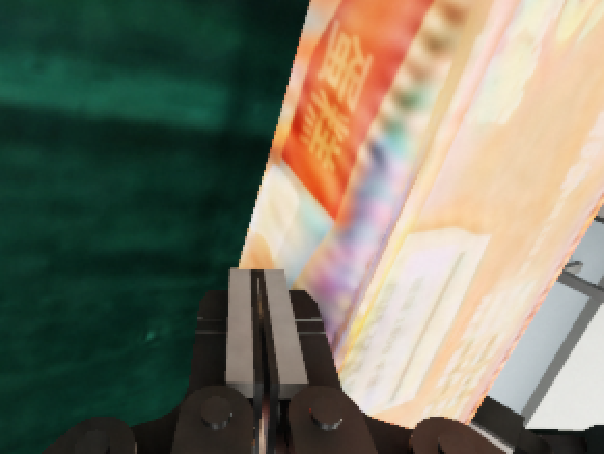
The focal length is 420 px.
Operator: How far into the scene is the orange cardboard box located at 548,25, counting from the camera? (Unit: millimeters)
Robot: 85 mm
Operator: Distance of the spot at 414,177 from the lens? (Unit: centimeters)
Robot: 8.8 cm
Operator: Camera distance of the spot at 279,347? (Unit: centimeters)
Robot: 8.3 cm
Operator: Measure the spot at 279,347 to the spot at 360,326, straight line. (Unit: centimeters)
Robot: 2.3 cm
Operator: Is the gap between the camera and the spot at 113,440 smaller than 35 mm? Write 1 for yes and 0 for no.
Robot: 0
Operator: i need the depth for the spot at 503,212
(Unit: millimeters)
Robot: 112 mm
